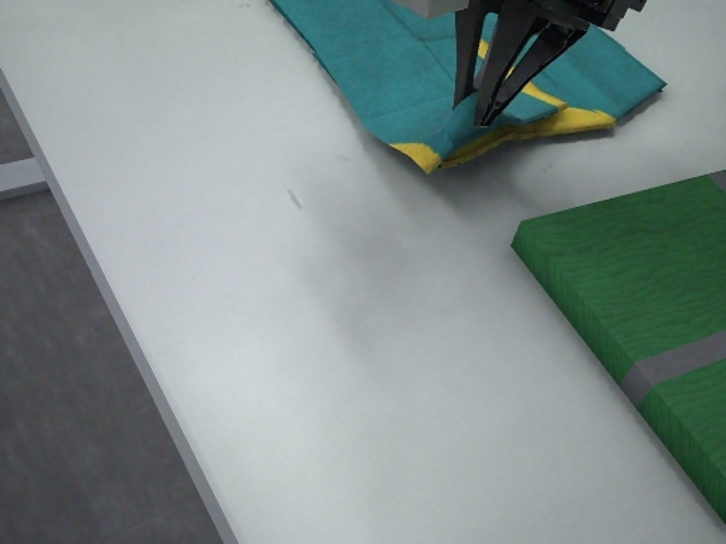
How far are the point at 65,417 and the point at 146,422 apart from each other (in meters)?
0.115

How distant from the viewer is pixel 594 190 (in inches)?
20.32

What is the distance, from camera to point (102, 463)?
1166mm

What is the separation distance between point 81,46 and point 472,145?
25.9cm

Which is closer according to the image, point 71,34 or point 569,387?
point 569,387

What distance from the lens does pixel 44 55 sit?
52.0 centimetres

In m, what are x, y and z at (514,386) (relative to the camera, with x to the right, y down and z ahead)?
(0.074, 0.056, 0.403)

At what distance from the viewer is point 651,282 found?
17.25 inches

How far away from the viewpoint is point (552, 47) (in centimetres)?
45.4

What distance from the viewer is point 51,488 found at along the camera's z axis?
1.131m

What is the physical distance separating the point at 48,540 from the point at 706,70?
955 millimetres

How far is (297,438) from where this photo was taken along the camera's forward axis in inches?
14.37

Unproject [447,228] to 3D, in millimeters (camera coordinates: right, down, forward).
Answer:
(48, -25, 471)

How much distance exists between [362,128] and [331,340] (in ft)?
0.562

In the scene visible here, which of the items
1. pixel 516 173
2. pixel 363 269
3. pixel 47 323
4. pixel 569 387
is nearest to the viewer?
pixel 569 387

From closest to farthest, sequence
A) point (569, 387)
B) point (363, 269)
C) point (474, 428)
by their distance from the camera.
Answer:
1. point (474, 428)
2. point (569, 387)
3. point (363, 269)

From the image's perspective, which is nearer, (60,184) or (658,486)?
(658,486)

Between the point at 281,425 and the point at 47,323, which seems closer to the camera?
the point at 281,425

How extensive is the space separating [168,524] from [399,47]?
79.7 centimetres

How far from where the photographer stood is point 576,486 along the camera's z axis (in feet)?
1.217

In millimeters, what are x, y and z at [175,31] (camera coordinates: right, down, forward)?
(-127, -163, 560)

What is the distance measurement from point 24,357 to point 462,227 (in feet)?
3.236

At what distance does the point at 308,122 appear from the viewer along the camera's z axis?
20.34 inches
